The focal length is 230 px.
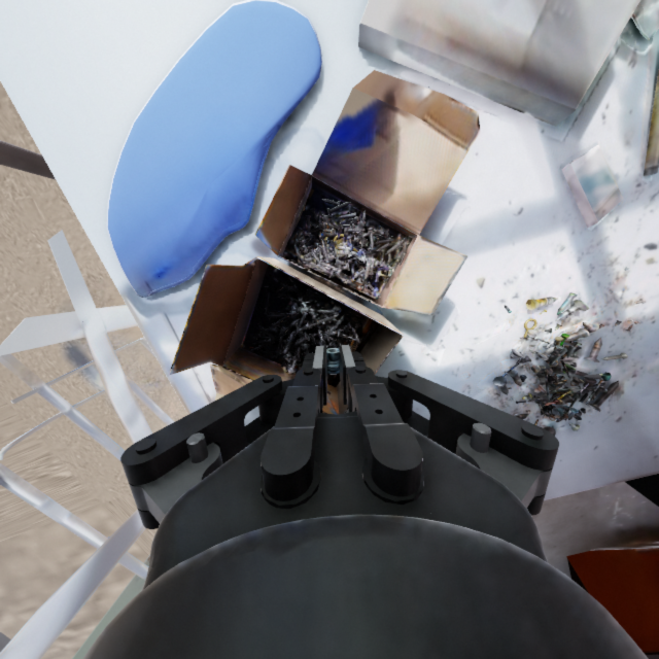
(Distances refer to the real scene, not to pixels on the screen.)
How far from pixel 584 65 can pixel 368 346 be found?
0.786 feet

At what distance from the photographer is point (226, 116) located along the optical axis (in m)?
0.163

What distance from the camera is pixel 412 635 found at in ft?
0.055

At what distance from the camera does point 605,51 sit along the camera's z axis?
15.5 centimetres

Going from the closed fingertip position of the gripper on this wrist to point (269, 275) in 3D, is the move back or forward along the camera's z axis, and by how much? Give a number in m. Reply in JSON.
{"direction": "forward", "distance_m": 0.034}

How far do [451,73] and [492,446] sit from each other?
23.4 centimetres

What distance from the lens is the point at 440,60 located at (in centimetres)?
15.7

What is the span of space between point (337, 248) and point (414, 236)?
5.8cm

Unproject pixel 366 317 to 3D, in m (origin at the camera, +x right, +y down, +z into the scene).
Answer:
(0.031, -0.010, 0.198)

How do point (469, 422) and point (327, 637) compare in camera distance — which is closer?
point (327, 637)

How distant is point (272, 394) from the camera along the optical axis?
102mm

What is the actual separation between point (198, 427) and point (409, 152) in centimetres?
18.8

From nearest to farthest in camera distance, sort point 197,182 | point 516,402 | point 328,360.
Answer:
point 328,360 → point 197,182 → point 516,402

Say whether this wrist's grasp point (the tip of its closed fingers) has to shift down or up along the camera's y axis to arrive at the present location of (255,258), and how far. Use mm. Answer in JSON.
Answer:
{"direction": "up", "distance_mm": 65}

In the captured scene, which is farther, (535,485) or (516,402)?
(516,402)

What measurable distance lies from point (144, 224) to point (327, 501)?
0.228 m

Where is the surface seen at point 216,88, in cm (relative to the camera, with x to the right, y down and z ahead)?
(-7.6, -16.4, 15.9)

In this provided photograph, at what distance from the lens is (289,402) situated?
81 mm

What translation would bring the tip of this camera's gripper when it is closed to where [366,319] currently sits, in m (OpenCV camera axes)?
(0.028, -0.030, 0.046)

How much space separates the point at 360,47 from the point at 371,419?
0.792 feet

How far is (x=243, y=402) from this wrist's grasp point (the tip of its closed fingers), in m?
0.071

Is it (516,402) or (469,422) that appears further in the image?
(516,402)

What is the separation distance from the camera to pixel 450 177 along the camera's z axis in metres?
0.157

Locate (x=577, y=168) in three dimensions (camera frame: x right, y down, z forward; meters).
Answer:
(0.192, -0.125, 0.182)

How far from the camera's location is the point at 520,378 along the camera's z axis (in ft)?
0.768

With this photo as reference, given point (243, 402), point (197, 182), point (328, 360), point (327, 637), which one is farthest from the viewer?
point (197, 182)

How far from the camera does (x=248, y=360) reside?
190mm
